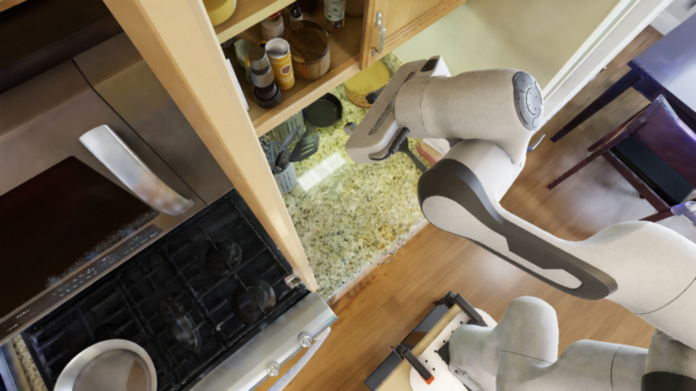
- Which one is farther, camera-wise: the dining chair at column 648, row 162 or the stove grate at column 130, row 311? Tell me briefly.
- The dining chair, by depth.
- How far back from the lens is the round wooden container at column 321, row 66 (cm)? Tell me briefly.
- Around 82.3 cm.
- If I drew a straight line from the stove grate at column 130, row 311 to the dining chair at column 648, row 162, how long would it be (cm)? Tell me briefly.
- Roughly 230.2 cm in a straight line.
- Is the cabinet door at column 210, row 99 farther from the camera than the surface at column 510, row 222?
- nope
